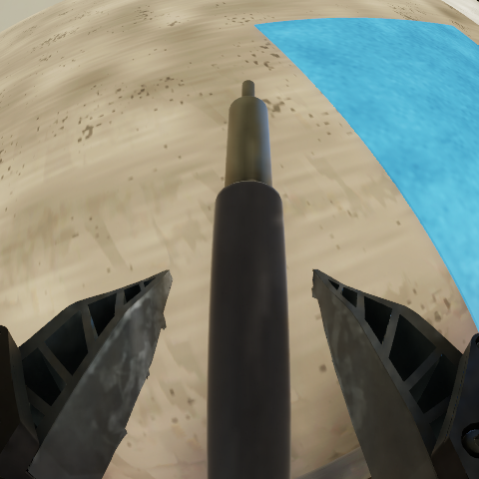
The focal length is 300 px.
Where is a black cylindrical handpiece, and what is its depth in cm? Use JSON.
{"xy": [256, 417], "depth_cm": 8.1}
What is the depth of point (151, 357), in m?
0.079
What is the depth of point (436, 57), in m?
0.225
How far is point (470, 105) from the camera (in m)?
0.192
